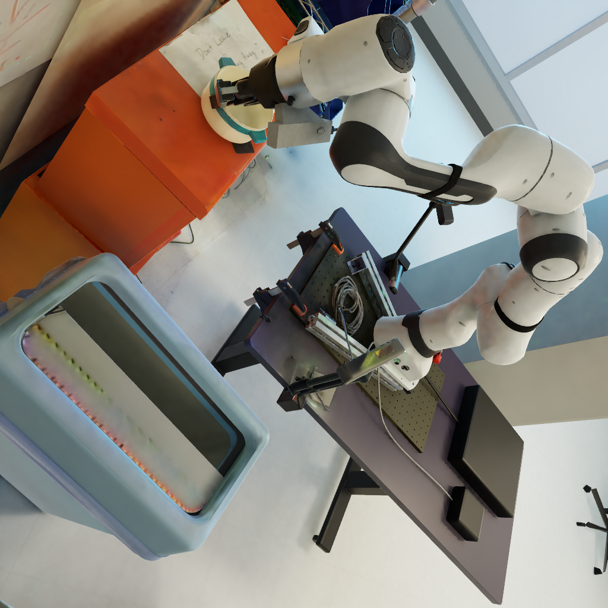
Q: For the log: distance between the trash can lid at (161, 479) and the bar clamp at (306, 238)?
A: 81.3 cm
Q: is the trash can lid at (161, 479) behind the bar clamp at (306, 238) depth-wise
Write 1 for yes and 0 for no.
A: 0
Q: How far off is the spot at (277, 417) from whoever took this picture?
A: 205.5 cm
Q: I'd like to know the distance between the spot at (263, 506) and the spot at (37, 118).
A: 154.4 cm
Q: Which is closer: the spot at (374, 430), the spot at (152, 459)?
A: the spot at (152, 459)
